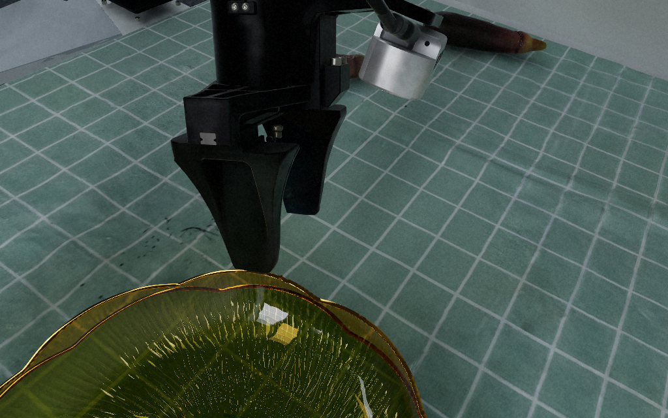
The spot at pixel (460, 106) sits 0.578 m from the camera.
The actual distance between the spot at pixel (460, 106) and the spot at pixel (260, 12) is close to 0.406 m.
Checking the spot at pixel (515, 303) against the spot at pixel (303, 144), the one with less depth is the spot at pixel (303, 144).
